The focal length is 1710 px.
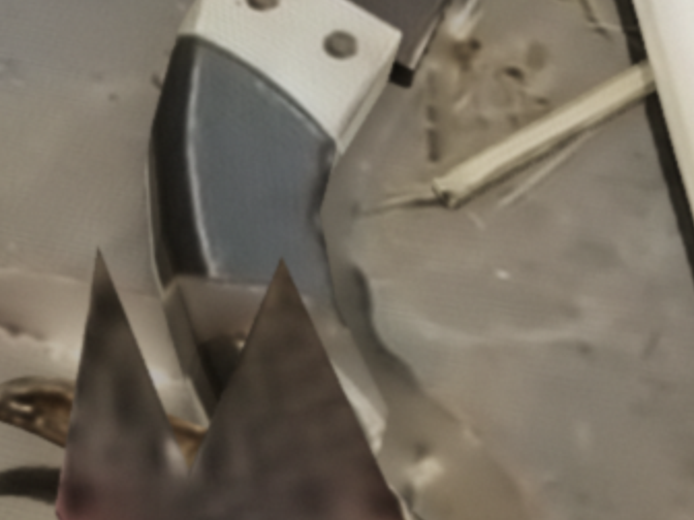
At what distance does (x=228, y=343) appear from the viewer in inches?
16.52

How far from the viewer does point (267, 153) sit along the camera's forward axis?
1.468 ft

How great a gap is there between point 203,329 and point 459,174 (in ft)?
0.30

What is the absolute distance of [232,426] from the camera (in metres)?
0.12

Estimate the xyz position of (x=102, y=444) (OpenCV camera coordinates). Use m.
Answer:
(-0.016, 0.012, 0.114)

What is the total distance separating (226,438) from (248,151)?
33.5cm

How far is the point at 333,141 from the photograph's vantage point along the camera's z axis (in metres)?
0.45

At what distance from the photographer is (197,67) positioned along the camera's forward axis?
0.46 metres

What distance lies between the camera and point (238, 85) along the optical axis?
457 millimetres

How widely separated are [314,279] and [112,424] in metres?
0.32

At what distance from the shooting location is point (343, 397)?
118 mm

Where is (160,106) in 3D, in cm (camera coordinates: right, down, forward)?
(-5.0, -4.1, 45.2)

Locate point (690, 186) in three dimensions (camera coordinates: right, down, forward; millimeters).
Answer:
(92, -20, 465)

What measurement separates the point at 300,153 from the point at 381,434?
8.1 cm

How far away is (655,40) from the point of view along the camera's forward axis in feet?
1.59

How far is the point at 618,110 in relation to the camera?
1.600 ft
